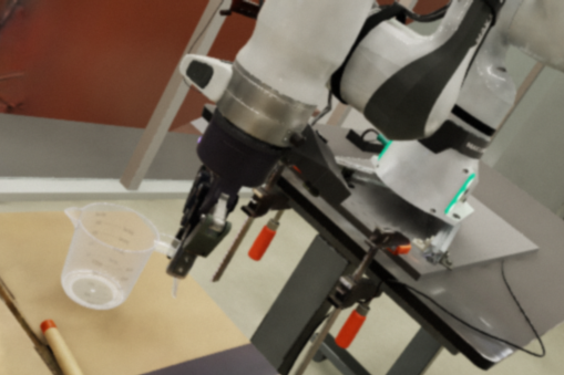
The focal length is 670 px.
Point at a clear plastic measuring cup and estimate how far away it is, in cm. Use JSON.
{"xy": [120, 256], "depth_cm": 63.5}
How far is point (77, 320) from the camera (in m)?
0.656
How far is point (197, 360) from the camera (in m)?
0.707
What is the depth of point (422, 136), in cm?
64.8
